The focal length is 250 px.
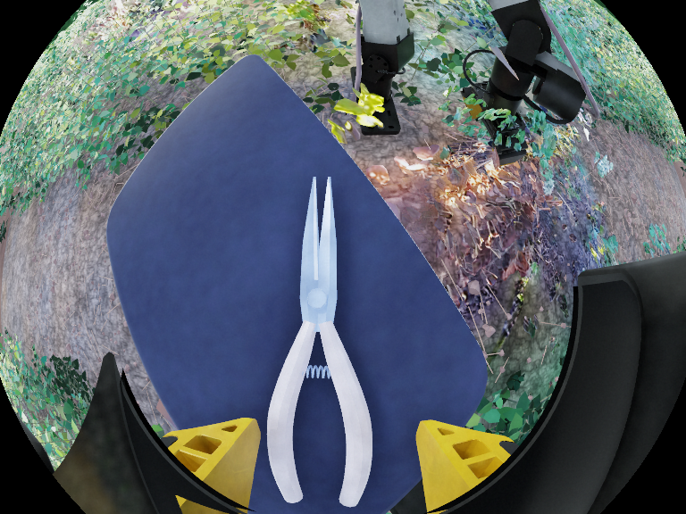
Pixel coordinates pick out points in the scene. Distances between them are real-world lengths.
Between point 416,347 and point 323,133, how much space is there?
122mm

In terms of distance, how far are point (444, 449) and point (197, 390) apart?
0.117m

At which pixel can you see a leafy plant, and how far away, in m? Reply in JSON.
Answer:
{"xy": [544, 147], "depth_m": 0.218}

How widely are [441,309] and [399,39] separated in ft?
1.197

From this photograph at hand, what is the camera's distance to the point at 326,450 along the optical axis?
0.317 feet

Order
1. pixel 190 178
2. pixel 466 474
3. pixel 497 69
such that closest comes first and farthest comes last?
pixel 466 474
pixel 190 178
pixel 497 69

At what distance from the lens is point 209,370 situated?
10.5cm

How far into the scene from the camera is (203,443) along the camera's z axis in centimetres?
6.4

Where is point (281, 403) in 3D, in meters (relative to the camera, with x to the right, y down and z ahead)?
(-0.026, 0.062, 0.091)

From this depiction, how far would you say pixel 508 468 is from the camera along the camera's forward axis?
0.009m

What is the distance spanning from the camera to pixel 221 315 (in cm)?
11.0

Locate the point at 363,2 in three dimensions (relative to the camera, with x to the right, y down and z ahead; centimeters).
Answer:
(2.8, -34.1, 20.9)

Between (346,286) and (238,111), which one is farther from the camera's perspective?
(238,111)

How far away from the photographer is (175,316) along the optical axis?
0.361 feet

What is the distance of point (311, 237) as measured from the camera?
0.110 meters

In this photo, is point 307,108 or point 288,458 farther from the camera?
point 307,108

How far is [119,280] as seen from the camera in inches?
4.49

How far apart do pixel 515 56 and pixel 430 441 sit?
13.77 inches
